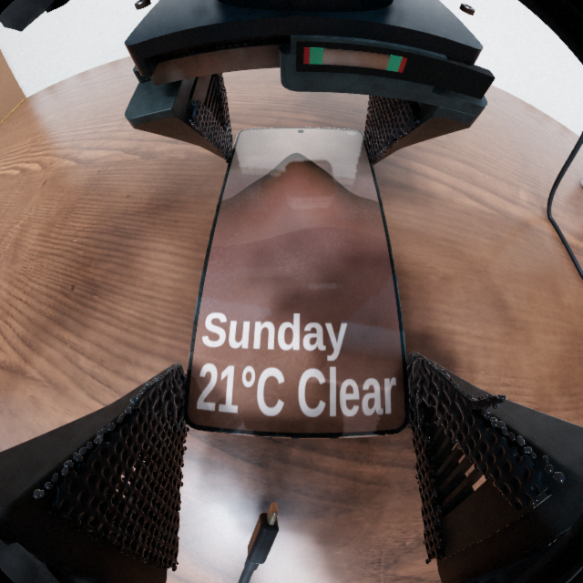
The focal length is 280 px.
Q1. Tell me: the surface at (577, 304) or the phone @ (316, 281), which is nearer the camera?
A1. the phone @ (316, 281)

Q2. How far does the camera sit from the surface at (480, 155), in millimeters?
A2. 197 mm

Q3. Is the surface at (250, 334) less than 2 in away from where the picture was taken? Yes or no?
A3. no

